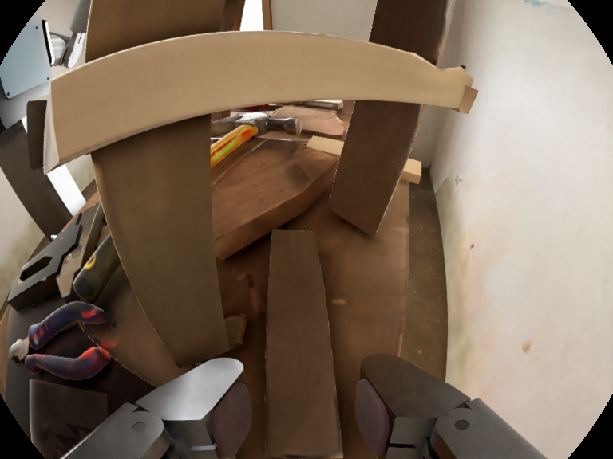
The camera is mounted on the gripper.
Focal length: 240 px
Comparing the wooden stool at <162, 147> with the dark brown wood block at <308, 411>, the object at greater depth is the dark brown wood block.
In this image, the depth of the spot at pixel <302, 157> is roughly 25.2 centimetres.
The difference in camera distance, the spot at pixel <491, 41> minus the spot at pixel <309, 429>, is 59.4 centimetres.
The straight-line distance between the wooden stool at <162, 147> and the dark brown wood block at <308, 411> is 13.1 centimetres.
In the real scene, the spot at pixel <302, 157> and the spot at pixel <253, 389> are separated by 22.2 centimetres, point to point.
